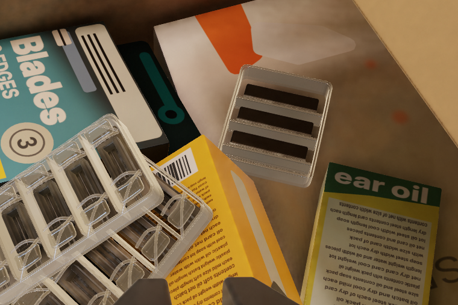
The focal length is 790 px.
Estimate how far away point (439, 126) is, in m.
0.361
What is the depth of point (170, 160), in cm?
31.9
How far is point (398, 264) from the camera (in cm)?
30.3
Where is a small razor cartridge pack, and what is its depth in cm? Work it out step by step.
Pixel: (263, 123)
Opposite edges: (226, 114), (322, 136)
Size in the image = √((322 − 226)² + (136 − 114)²) = 98 px
True size ≈ 4.3 cm
Distance = focal length × true size / size in the image = 790 × 4.3 / 98 = 34.7 cm
